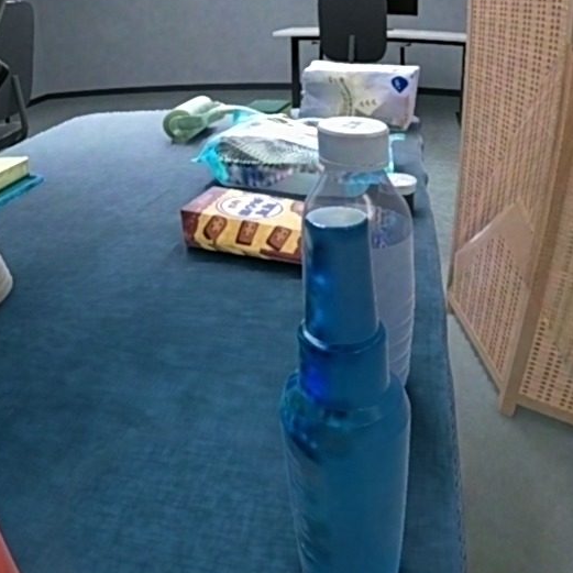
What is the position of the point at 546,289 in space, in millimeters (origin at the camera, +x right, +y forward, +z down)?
(582, 1175, 8)

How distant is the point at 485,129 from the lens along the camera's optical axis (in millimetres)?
1389

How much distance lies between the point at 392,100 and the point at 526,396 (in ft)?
2.81

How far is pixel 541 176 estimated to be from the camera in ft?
3.67

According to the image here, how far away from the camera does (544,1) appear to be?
99.5 cm

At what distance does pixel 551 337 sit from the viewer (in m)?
1.21

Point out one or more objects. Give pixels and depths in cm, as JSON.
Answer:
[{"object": "blue spray bottle", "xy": [357, 544], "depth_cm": 17.2}]

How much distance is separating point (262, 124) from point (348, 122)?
439 millimetres

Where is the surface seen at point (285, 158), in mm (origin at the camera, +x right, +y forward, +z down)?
(-2, 599, -138)

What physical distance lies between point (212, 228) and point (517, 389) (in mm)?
1109

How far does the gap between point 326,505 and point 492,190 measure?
1368mm

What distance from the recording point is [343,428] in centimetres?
15.2

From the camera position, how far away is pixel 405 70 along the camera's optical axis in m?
0.84

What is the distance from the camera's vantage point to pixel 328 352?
0.486ft

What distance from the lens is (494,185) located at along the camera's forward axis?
4.499 feet
